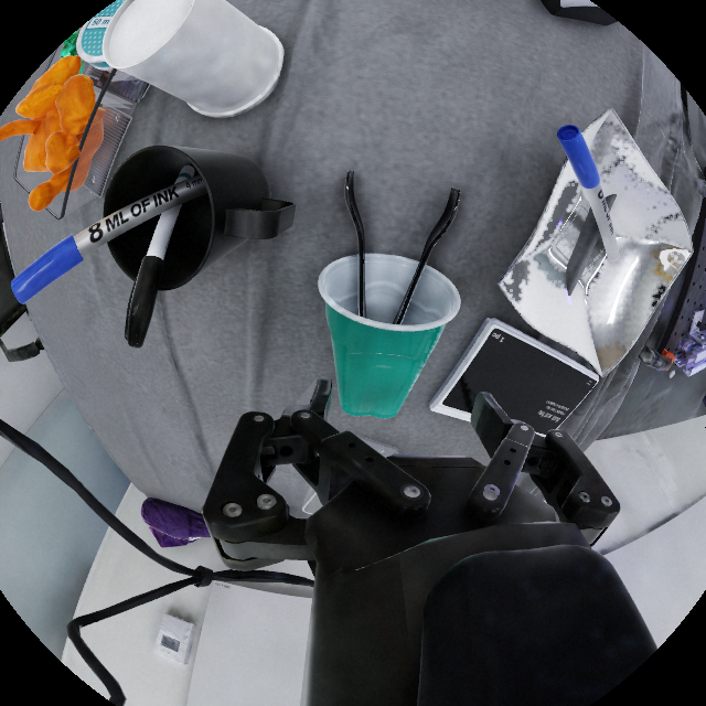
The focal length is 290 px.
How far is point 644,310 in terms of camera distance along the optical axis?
18.5cm

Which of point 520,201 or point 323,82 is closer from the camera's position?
point 323,82

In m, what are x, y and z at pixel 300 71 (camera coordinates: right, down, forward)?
(-0.039, -0.207, 0.142)

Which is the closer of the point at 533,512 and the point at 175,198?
the point at 533,512

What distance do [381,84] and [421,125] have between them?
0.149 ft

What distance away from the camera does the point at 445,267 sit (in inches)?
8.91

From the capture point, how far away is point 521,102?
5.54 inches

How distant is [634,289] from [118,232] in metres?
0.420

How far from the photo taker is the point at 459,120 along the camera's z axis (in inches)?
6.44

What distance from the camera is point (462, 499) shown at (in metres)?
0.080

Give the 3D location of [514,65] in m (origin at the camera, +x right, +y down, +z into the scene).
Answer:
(0.128, -0.228, 0.125)

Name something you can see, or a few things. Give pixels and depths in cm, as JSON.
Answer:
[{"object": "pen", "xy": [606, 220], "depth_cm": 15.1}, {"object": "purple folded fabric", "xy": [183, 526], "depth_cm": 50.9}, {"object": "green cup", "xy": [386, 359], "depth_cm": 18.7}, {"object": "white cup", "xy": [220, 53], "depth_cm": 8.6}, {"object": "white marker", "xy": [158, 246], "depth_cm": 13.4}]

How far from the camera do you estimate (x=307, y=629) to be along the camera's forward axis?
41.5 centimetres

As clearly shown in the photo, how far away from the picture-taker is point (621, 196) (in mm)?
156

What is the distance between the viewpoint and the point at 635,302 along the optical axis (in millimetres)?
192

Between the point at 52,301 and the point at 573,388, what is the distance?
0.706 m

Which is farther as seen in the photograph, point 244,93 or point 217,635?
point 217,635

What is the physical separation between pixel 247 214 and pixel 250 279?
11.8 centimetres
